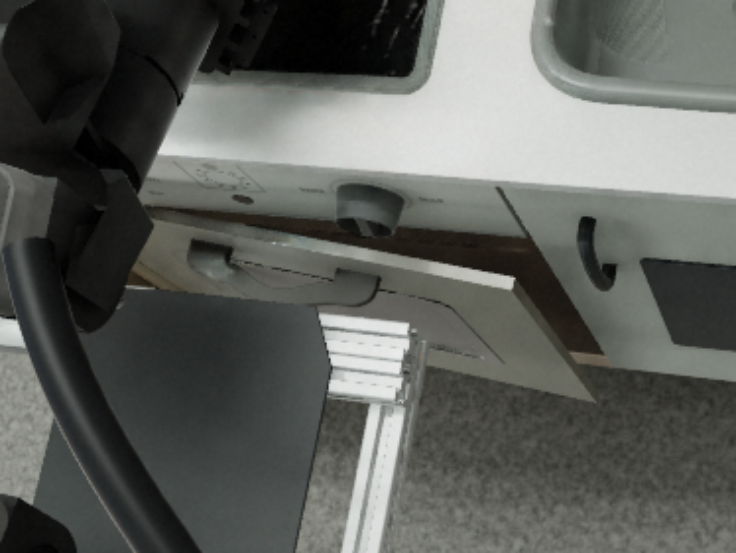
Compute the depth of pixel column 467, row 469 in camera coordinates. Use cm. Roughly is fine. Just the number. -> 133
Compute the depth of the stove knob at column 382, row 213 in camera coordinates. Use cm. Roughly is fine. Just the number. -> 73
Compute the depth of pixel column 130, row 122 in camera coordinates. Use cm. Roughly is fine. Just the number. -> 58
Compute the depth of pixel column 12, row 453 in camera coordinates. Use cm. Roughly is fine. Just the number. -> 150
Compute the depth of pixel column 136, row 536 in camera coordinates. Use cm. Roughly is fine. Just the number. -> 28
